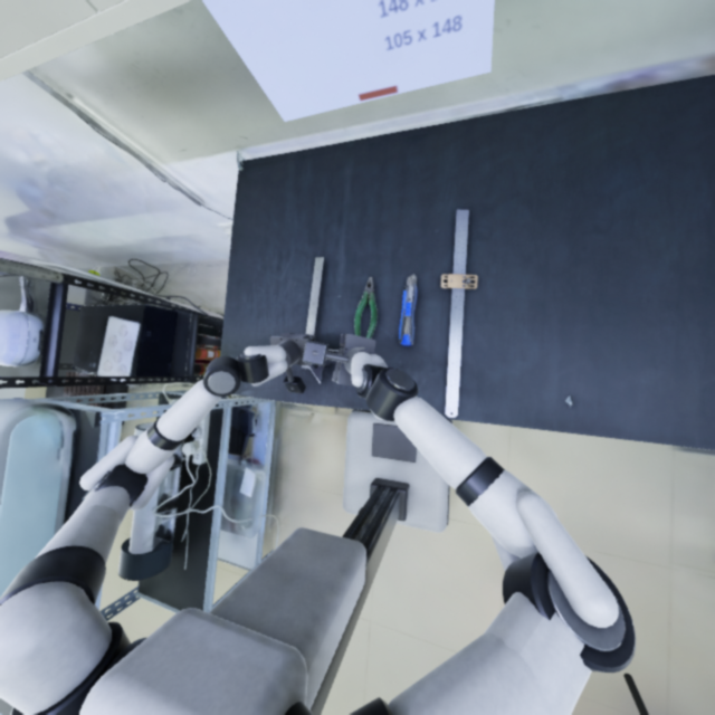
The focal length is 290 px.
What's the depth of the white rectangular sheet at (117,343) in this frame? It's about 1395 mm away.
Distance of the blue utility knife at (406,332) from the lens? About 693 mm.
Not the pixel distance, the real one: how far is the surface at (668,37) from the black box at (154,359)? They're about 1904 mm apart.
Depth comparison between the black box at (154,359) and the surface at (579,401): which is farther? It would be the black box at (154,359).
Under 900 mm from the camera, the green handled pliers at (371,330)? Yes.
